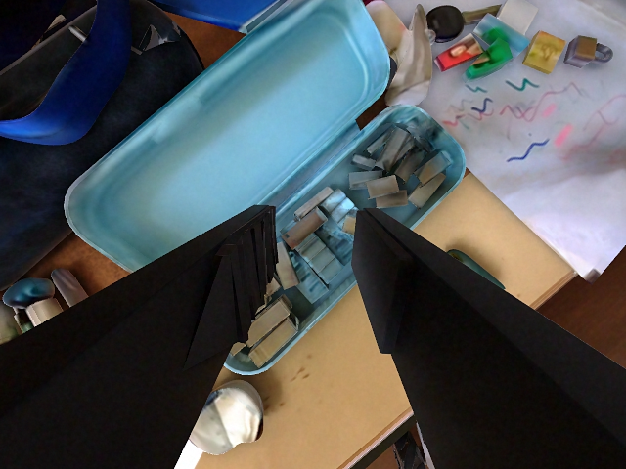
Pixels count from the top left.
The yellow rectangular block at pixel (545, 49) sits 15.1 cm from the camera.
The camera sees the key at pixel (452, 25) at a depth of 15.1 cm.
The camera sees the small padlock at pixel (579, 54) at a depth of 14.8 cm.
The distance of the small padlock at pixel (579, 54) from the key at pixel (452, 25) is about 10.2 cm.
Taking the blue lanyard at pixel (86, 68) as the reference, point (205, 16) is farther away by 2.5 cm.
Measured in 3D, the distance from point (181, 152) to the yellow rectangular block at pixel (545, 49) is 29.3 cm.
